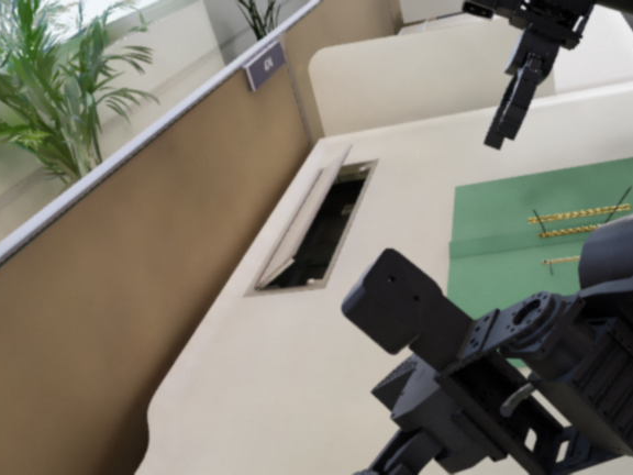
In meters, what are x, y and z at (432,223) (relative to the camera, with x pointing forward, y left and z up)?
(1.115, -0.191, 0.023)

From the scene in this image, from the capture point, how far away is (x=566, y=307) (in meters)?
0.363

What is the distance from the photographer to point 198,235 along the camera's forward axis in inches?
44.74

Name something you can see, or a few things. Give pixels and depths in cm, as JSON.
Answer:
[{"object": "gold metal clip strip", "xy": [612, 208], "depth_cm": 99.1}]

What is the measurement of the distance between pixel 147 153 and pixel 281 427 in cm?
47.0

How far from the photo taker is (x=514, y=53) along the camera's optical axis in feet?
3.077

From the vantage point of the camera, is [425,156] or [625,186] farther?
[425,156]

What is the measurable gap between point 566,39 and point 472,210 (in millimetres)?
307

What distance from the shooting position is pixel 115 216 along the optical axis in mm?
933

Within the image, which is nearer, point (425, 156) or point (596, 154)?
point (596, 154)

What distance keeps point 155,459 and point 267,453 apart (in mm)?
141

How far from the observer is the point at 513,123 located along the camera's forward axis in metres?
0.897

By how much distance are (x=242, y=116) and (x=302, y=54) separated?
446 millimetres

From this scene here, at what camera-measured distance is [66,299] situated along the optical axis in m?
0.825

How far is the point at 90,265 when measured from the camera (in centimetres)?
87.3

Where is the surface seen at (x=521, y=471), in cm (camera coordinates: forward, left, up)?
(62.6, -19.1, -21.7)

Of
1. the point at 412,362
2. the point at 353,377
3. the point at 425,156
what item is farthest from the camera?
the point at 425,156

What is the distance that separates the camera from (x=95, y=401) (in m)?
0.853
